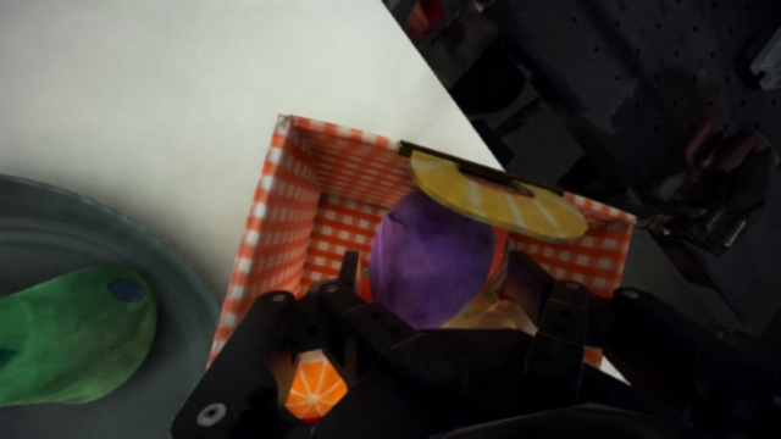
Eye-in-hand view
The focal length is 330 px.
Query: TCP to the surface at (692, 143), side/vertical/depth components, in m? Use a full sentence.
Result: Move the gripper 0.213 m to the right, 0.056 m up and 0.092 m forward.
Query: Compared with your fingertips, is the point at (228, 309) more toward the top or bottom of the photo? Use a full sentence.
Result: The point at (228, 309) is nearer the bottom of the photo than the fingertips.
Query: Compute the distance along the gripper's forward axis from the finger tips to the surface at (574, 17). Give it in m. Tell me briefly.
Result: Still 0.084 m.
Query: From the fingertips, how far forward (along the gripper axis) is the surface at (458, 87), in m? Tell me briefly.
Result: Still 0.265 m.
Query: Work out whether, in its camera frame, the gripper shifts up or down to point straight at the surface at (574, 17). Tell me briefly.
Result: Should be up.
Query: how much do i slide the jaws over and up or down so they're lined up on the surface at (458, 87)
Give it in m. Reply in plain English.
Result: 0.066 m to the right and 0.111 m up in the end effector's frame.
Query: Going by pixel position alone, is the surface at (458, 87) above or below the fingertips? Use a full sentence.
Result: In the camera image, the surface at (458, 87) is above the fingertips.
